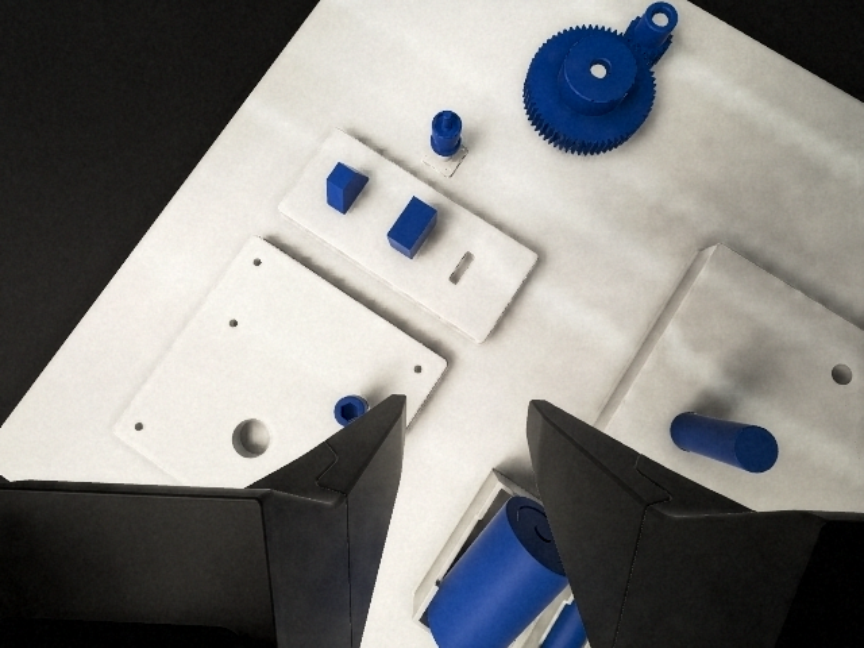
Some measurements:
how much up/down does the arm need to go, in the end effector's frame, to face the blue stepped cylinder at x=446, y=143 straight on
Use inches.

3.2 up

How far in the gripper's pointing direction does the blue peg at x=714, y=436 lie beyond the fingertips, in inches? Digits only.

1.3

Should the jaws be shifted right to match up with the blue peg at x=714, y=436?

yes

how should the end effector move to reach the large blue gear at x=578, y=126, relative to itself
Use inches.

2.3 right, 3.6 up and 4.5 forward

Is the gap between the fingertips and the blue block at x=346, y=193 smaller than 10 inches?

yes

Give me the in-plane correction for aiming the gripper at pixel x=259, y=327. Use inches.

3.5 left and 0.0 up

As the gripper's camera sees it, which way, up or down, to aim at the blue peg at x=714, y=436?

down

